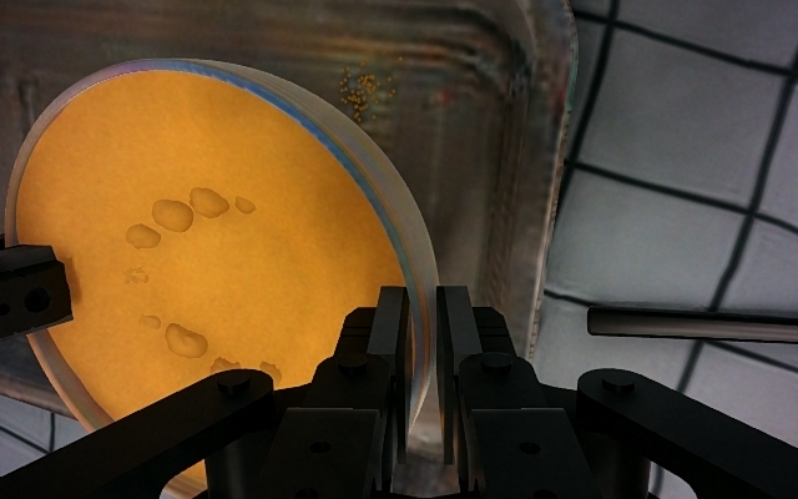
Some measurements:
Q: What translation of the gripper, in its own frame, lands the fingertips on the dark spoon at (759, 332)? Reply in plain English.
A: Measured from the fingertips in the gripper's own frame, the dark spoon at (759, 332) lies 0.088 m right, 0.011 m down and 0.031 m forward.
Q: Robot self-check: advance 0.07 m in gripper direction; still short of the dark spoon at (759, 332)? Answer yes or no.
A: No
